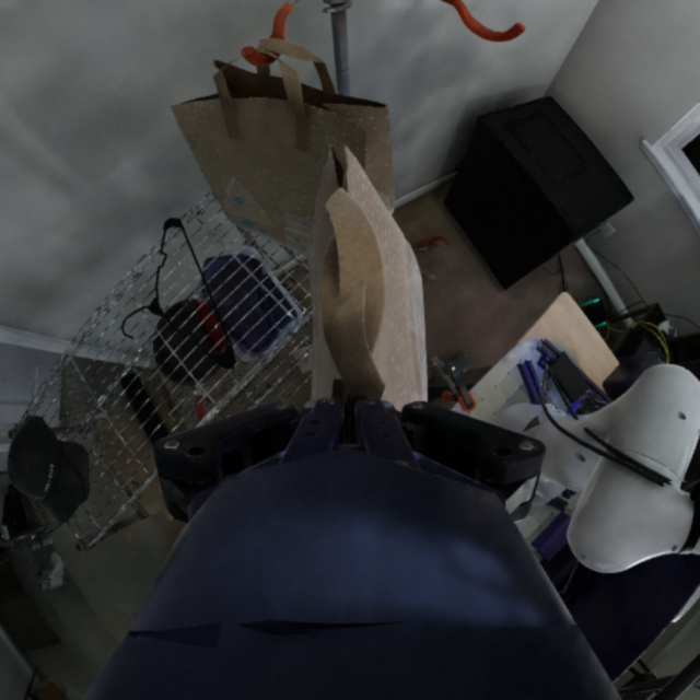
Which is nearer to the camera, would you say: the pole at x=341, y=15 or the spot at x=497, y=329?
The pole at x=341, y=15
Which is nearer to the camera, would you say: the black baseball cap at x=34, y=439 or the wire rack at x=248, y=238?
The black baseball cap
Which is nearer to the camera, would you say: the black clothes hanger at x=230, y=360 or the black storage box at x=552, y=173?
The black clothes hanger
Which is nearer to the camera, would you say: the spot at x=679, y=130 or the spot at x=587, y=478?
The spot at x=587, y=478
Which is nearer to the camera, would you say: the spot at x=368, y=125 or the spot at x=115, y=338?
The spot at x=368, y=125
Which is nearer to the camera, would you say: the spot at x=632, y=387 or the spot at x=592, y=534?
The spot at x=592, y=534
